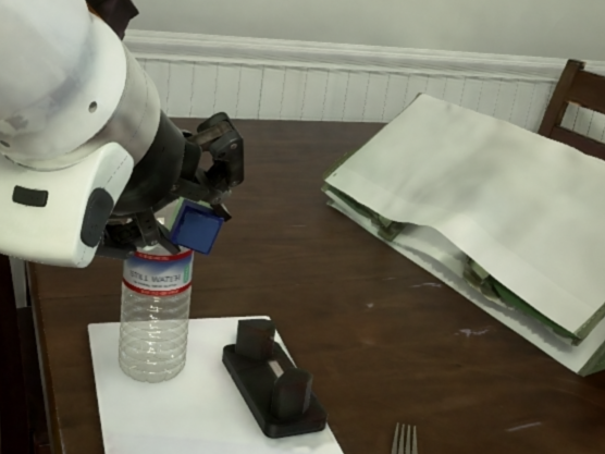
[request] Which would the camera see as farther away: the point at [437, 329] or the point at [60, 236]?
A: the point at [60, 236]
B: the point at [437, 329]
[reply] B: the point at [437, 329]
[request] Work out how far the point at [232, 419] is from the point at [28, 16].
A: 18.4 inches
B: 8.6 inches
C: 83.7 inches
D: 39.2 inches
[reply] A: 18.4 inches
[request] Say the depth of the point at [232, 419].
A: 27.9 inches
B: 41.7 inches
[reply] A: 27.9 inches
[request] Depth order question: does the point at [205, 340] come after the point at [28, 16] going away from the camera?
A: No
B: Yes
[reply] B: Yes
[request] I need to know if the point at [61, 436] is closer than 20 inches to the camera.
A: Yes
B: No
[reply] B: No
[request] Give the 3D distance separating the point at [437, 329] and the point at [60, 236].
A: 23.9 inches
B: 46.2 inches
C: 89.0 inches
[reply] A: 23.9 inches
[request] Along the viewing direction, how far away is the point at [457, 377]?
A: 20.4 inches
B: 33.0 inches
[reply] B: 33.0 inches
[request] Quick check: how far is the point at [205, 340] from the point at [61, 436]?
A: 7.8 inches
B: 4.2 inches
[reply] A: 7.8 inches
